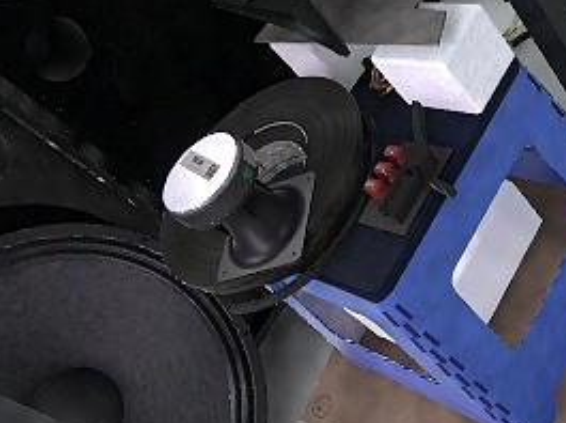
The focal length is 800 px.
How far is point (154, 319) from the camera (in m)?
1.01
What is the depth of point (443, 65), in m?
0.63
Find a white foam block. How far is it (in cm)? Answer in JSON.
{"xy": [477, 56], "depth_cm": 65.1}
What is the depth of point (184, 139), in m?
1.45
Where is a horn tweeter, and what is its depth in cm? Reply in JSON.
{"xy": [229, 174], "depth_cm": 60.8}
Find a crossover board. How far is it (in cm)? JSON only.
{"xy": [409, 193], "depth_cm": 63.7}
